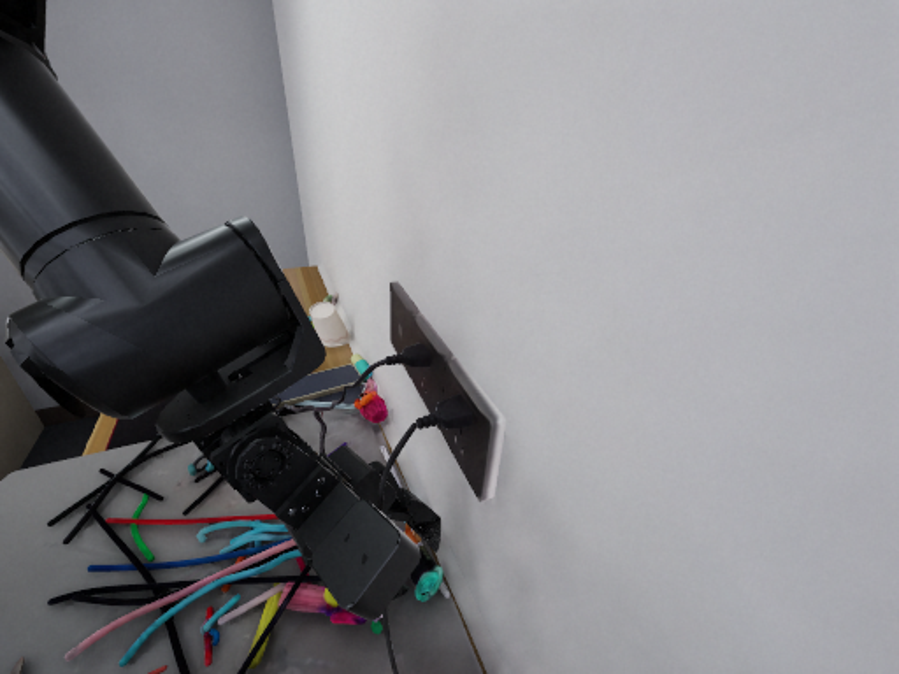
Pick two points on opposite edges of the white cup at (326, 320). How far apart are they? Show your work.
Physical size: about 10.2 cm
Edge pixels: (317, 303), (339, 345)
Size in the image = sqrt((339 - 317)^2 + (345 - 303)^2) = 47 px
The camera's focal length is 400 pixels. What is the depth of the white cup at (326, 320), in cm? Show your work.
Distance from the camera = focal length * physical size / size in the image = 400 * 10.2 / 47 = 86.8 cm
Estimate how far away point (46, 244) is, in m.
0.199
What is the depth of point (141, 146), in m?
1.348
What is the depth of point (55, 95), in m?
0.226
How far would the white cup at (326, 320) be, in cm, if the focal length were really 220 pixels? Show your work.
Distance from the camera = focal length * physical size / size in the image = 220 * 10.2 / 47 = 47.7 cm
